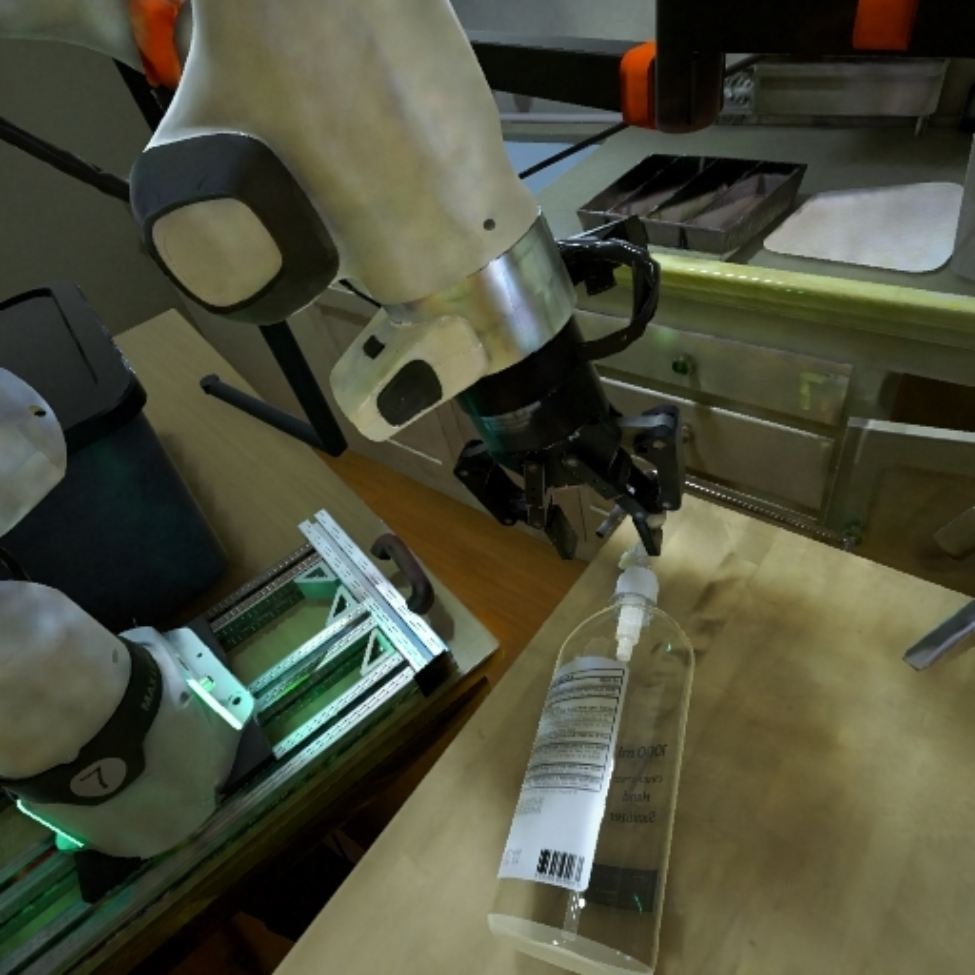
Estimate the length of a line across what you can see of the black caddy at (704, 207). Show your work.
Physical span ≈ 27.8 cm
Endpoints: (590, 198), (780, 214)
Span in pixels = √((780 - 590)² + (214 - 198)²) = 191 px
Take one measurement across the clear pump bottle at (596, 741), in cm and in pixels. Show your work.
Physical span ≈ 20.8 cm
Endpoints: (568, 969), (615, 594)
Span in pixels = √((615 - 568)² + (969 - 594)²) = 378 px
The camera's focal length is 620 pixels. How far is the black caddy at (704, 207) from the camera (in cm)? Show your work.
Distance = focal length × physical span / span in pixels = 620 × 27.8 / 191 = 90.2 cm
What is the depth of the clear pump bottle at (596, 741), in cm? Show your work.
Distance = focal length × physical span / span in pixels = 620 × 20.8 / 378 = 34.1 cm
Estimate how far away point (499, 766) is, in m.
0.42
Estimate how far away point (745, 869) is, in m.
0.35
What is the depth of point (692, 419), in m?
1.04
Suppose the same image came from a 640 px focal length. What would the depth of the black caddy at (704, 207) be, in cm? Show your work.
Distance = focal length × physical span / span in pixels = 640 × 27.8 / 191 = 93.2 cm
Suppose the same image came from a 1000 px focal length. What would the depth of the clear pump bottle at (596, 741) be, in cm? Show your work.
Distance = focal length × physical span / span in pixels = 1000 × 20.8 / 378 = 55.0 cm
